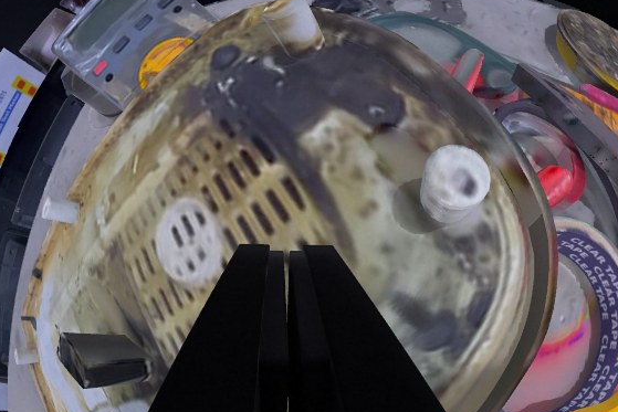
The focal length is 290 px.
**teleop check: sideways distance from claw to the red handled pliers? Report lengths in cm.**
14.0cm right

**From the fingertips, how far forward (along the gripper axis) is the red handled pliers? Report lengths in cm.**
Approx. 2.5cm

